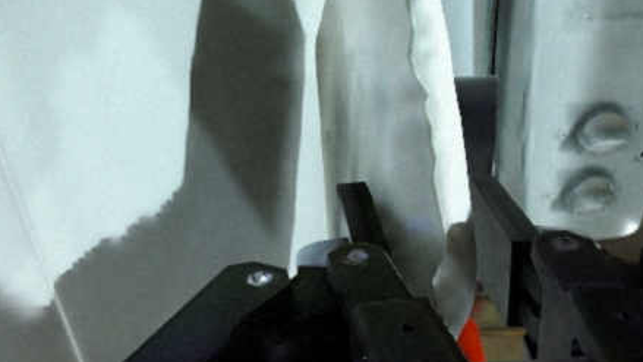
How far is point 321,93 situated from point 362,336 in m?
0.18

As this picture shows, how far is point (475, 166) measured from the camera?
430 mm

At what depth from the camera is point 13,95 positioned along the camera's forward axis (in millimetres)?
117

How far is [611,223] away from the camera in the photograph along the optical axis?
72.1cm

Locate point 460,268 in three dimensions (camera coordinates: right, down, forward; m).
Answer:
(0.030, 0.019, 0.141)

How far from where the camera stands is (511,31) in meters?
0.62

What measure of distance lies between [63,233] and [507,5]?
21.91 inches

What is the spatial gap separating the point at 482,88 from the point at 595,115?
23.1 centimetres

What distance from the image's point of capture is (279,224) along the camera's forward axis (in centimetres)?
29.7

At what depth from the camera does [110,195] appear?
152 millimetres

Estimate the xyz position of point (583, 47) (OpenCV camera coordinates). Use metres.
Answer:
(0.239, -0.122, 0.606)

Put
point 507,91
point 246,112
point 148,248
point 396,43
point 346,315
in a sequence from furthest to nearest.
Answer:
1. point 507,91
2. point 246,112
3. point 148,248
4. point 396,43
5. point 346,315

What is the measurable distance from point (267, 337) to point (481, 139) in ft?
1.13

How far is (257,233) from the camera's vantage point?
266 mm

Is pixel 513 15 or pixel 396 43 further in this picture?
pixel 513 15

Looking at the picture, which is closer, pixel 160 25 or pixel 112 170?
pixel 112 170

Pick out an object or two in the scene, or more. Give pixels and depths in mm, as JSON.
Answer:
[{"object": "knob", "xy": [610, 132], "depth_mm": 640}]

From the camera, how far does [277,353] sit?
0.12m
